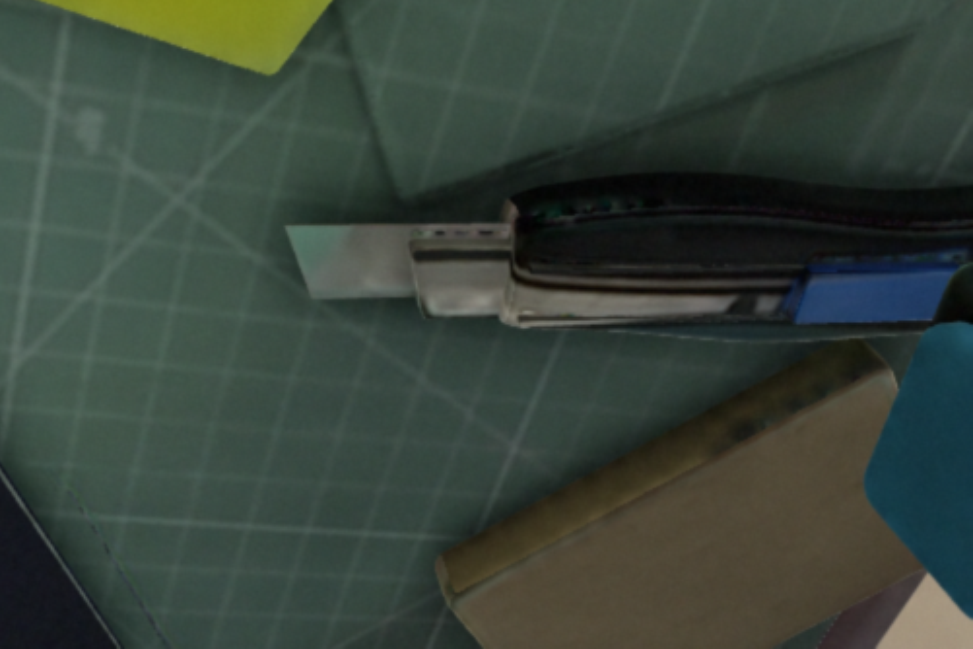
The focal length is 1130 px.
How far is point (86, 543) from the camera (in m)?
0.229
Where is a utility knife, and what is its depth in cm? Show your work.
Pixel: (892, 257)
Opposite edges: (623, 331), (631, 173)
Span in pixels = √((631 − 623)² + (331 − 173)²) = 158 px
True span ≈ 2.9 cm
Depth = focal length × true span ÷ span in pixels = 1130 × 2.9 ÷ 158 = 20.7 cm
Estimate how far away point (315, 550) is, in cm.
24.3
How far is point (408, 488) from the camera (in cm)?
23.9
